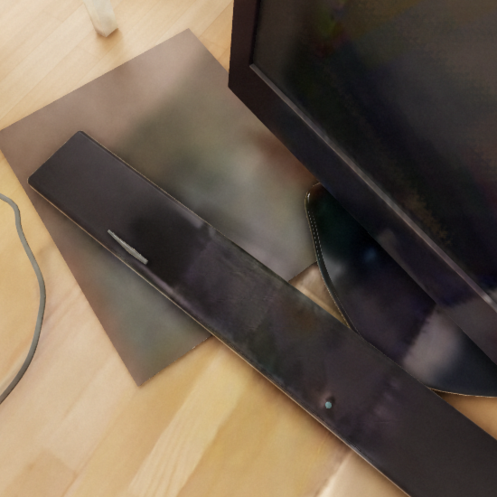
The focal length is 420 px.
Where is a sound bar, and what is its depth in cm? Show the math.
Position in the image: (424, 442)
Opposite edges: (318, 420), (374, 346)
Size in pixels = √((374 - 318)² + (420 - 346)²) = 93 px
Physical size ≈ 11.8 cm
Distance from the camera = focal length · physical size / size in pixels = 420 · 11.8 / 93 = 53.3 cm
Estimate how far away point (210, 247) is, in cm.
58.7
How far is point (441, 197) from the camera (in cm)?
42.5
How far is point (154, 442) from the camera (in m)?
0.532
